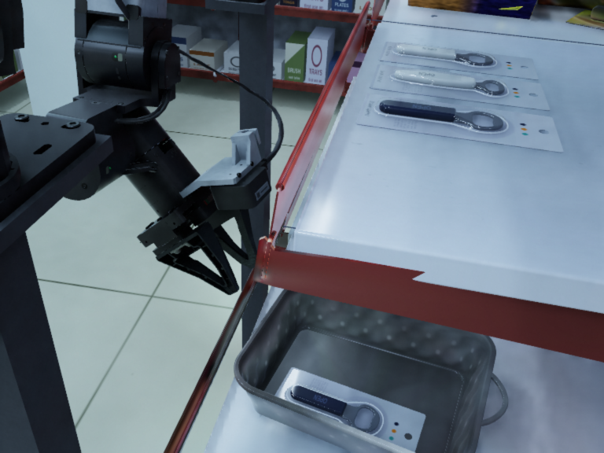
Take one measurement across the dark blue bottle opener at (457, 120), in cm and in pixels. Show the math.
Physical span ≈ 16.2 cm
Opposite edges: (361, 107), (558, 135)
Apparent span = √((558 − 361)² + (135 − 107)²) = 199 px
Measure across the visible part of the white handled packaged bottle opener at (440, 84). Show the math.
Physical span ≈ 16.1 cm
Opposite edges: (373, 76), (545, 97)
Apparent span = √((545 − 373)² + (97 − 76)²) = 173 px
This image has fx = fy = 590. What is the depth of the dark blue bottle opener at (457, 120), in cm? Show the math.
Depth = focal length × physical span ÷ apparent span = 590 × 16.2 ÷ 199 = 48.0 cm
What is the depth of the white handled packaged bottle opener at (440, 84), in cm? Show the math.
Depth = focal length × physical span ÷ apparent span = 590 × 16.1 ÷ 173 = 54.9 cm
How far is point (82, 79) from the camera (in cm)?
53.5
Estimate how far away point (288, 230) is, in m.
2.264
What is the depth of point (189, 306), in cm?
187.9
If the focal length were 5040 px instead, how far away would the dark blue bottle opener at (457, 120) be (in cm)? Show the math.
Depth = focal length × physical span ÷ apparent span = 5040 × 16.2 ÷ 199 = 410.3 cm
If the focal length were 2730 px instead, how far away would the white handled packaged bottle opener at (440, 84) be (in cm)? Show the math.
Depth = focal length × physical span ÷ apparent span = 2730 × 16.1 ÷ 173 = 254.1 cm
